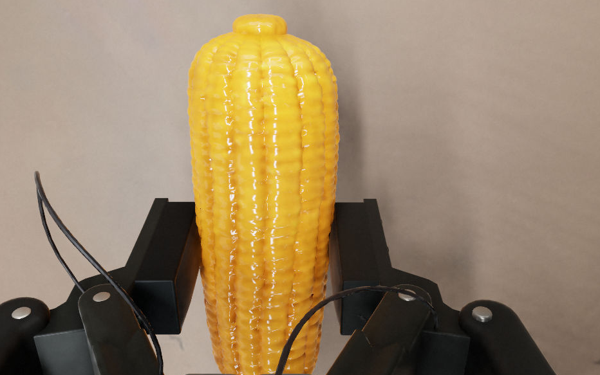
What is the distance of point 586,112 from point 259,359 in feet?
0.752

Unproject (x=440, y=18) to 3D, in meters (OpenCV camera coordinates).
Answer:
(0.071, -0.086, 0.304)

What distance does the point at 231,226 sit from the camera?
0.177m

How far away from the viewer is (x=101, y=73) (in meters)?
0.316

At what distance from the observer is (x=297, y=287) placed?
185 millimetres

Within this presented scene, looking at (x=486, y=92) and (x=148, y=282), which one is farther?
(x=486, y=92)

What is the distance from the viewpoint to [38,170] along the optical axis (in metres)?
0.334

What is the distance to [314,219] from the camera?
180 millimetres

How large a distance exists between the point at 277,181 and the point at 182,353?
0.777ft

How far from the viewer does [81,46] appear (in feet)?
1.024

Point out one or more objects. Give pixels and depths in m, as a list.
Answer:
- corn (279, 265): 0.179 m

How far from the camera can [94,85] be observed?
1.045ft

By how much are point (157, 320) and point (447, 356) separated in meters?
0.081

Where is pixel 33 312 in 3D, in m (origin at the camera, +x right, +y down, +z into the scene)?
(-0.066, 0.031, 0.146)

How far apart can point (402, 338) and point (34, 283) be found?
0.286 meters

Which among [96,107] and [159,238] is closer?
[159,238]

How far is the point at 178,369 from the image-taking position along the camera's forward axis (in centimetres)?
37.4
